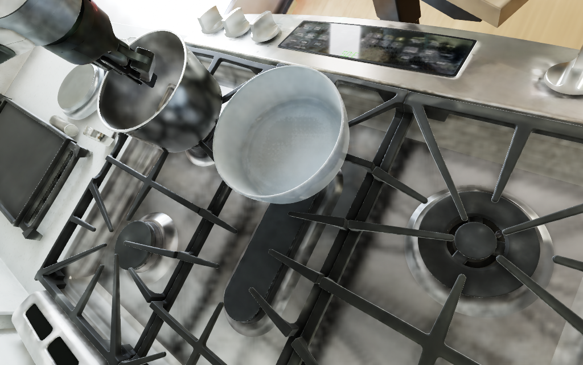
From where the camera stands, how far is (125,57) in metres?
0.409

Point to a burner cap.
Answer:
[479,235]

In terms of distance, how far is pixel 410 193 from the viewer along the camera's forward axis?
0.373 metres

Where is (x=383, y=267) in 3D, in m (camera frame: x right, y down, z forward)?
(0.120, 0.110, 0.427)

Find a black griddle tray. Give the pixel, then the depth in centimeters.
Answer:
(20, 157), 80.2 centimeters

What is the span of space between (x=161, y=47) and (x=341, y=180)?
1.173 ft

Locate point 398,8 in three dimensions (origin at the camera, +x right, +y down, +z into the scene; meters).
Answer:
(0.244, -0.397, 0.748)

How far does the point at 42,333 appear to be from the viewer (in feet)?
1.714

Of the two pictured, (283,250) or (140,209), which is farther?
(140,209)

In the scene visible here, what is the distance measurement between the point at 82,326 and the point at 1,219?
1.589 feet

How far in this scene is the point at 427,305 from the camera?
393 mm

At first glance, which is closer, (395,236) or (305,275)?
(305,275)

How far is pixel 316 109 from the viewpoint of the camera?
0.450m

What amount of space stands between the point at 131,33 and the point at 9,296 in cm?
63.3

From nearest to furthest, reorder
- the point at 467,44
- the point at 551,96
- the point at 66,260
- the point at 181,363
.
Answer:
the point at 551,96 → the point at 467,44 → the point at 181,363 → the point at 66,260

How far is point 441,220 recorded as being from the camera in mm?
384

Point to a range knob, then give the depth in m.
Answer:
(213, 17), 0.652 m

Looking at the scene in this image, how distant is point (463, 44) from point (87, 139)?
77.0 cm

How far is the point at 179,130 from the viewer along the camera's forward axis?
1.578 ft

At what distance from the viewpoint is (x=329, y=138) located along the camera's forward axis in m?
0.429

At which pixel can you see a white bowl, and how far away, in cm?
(307, 124), 45.1 cm
